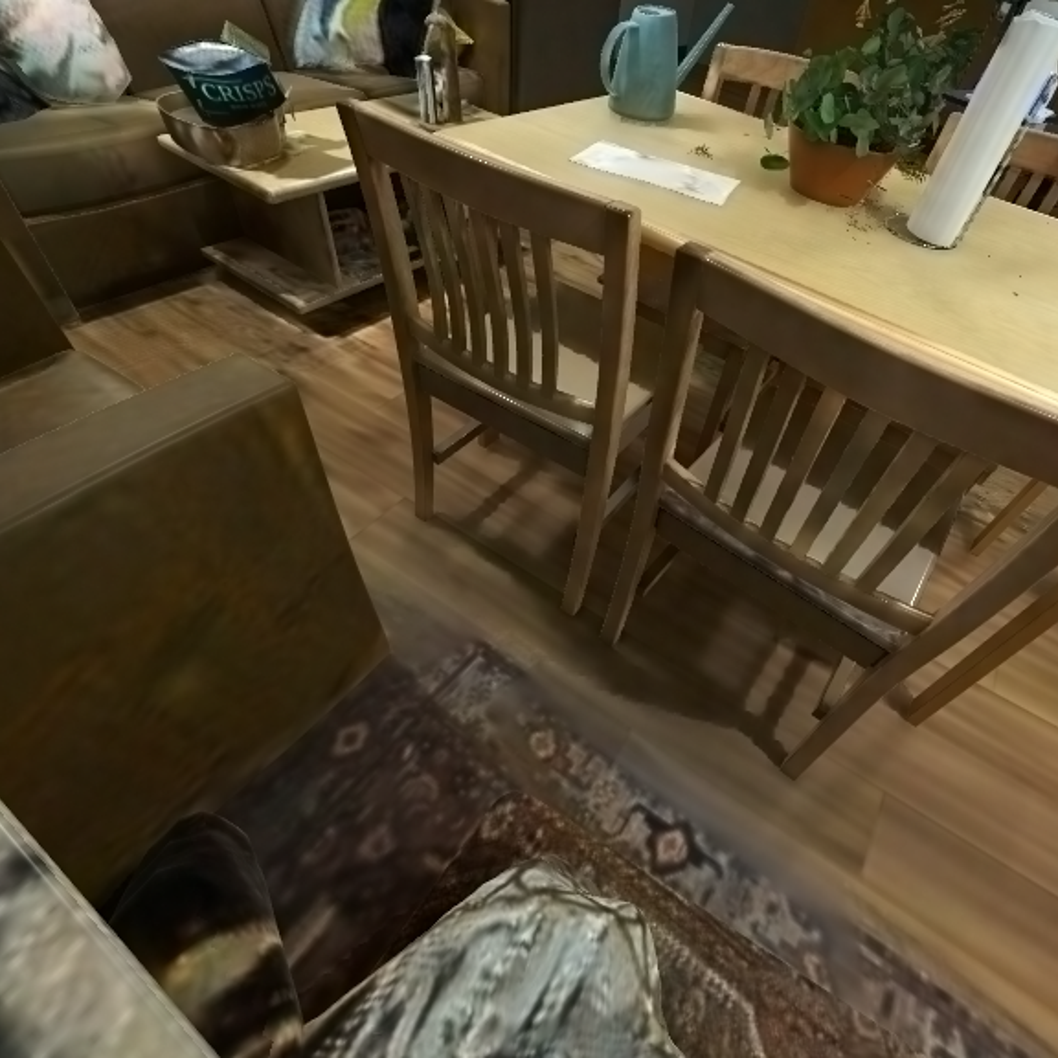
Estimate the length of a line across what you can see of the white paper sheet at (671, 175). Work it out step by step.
Physical span ≈ 27.4 cm
Edge pixels: (585, 150), (728, 192)
Apparent span = √((728 − 585)² + (192 − 150)²) = 149 px
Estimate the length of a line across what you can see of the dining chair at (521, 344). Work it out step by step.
Physical span ≈ 53.0 cm
Edge pixels: (400, 368), (648, 320)
Apparent span = √((648 − 400)² + (368 − 320)²) = 253 px
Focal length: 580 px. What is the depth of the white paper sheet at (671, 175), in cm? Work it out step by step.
Distance = focal length × physical span / apparent span = 580 × 27.4 / 149 = 106.7 cm
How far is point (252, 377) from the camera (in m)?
0.663
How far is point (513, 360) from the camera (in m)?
1.097
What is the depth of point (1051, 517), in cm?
55.1
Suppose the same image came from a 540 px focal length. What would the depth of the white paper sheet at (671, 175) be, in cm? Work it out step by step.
Distance = focal length × physical span / apparent span = 540 × 27.4 / 149 = 99.3 cm
